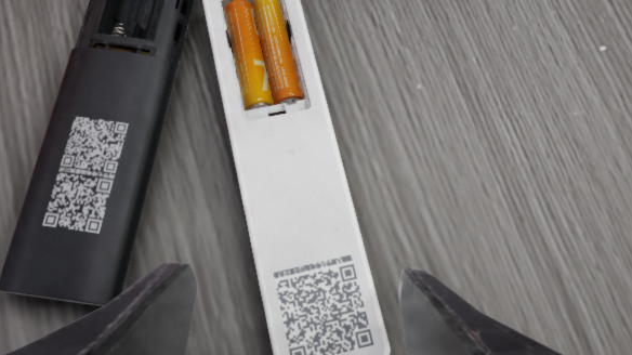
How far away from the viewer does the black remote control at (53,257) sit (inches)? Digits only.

7.2

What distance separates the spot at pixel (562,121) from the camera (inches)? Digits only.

8.5

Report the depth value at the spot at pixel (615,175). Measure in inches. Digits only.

8.2

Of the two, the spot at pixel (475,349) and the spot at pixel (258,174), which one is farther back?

spot at pixel (258,174)

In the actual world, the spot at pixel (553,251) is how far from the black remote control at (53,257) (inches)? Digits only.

6.8

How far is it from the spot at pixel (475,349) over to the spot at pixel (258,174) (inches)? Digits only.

4.2

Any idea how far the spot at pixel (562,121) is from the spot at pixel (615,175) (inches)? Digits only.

1.1

